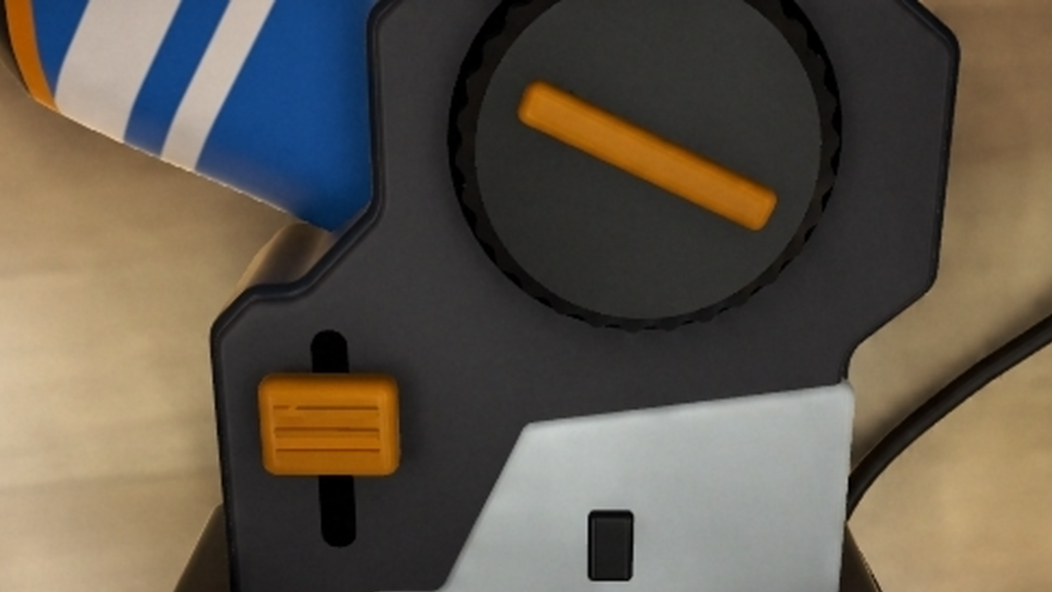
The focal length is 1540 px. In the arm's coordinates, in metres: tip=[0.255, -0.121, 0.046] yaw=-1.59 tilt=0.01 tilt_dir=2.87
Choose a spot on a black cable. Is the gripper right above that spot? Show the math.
Black cable: at (1003, 361)
Going straight down, the gripper lands at: (531, 505)
Offset right in the image ≈ 0.056 m
Offset up in the image ≈ 0.021 m
Image right, in the arm's axes = (cos(yaw), sin(yaw)) = (cos(-1.59), sin(-1.59)) = (-0.019, -1.000)
Image up, in the arm's axes = (-sin(yaw), cos(yaw)) = (1.000, -0.019)
Move = offset right · image right + offset up · image up = 0.056 · (-0.019, -1.000) + 0.021 · (1.000, -0.019) = (0.020, -0.056) m
Target = tip + move = (0.255, -0.121) + (0.020, -0.056) = (0.275, -0.177) m
Distance to move = √(0.020² + (-0.056)²) = 0.059 m
Lined up (within 0.02 m)? 0.059 ≥ 0.02, so no
